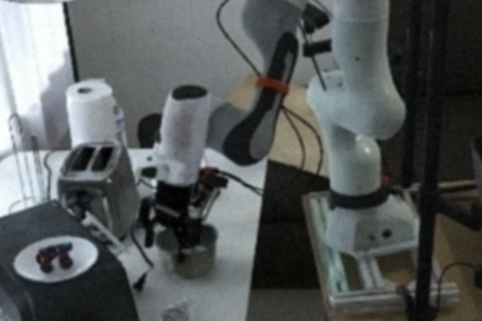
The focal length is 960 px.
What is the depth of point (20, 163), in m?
2.89
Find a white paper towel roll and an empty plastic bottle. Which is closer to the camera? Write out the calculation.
White paper towel roll: at (97, 107), depth ≈ 252.0 cm
Empty plastic bottle: at (174, 316), depth ≈ 204.7 cm
Comparison: 204.7 < 252.0
Closer: empty plastic bottle
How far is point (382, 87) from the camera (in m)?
1.97
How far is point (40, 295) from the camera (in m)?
1.90
